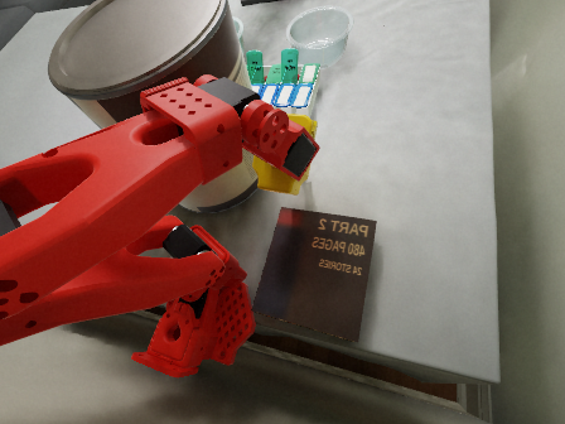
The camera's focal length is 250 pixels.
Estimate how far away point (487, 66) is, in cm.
35.0
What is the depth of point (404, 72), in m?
0.377
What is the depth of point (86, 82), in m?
0.191
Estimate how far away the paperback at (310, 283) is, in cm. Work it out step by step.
Real size ≈ 12.6 cm
Edge pixels: (304, 326), (322, 212)
Apparent size = √((322 − 304)² + (326 − 212)²) = 115 px
Distance from the camera = focal length × real size / apparent size = 250 × 12.6 / 115 = 27.4 cm
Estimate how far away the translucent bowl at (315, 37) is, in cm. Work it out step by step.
Real size ≈ 9.7 cm
Edge pixels: (286, 30), (346, 40)
Apparent size = √((346 − 286)² + (40 − 30)²) = 61 px
Distance from the camera = focal length × real size / apparent size = 250 × 9.7 / 61 = 39.8 cm
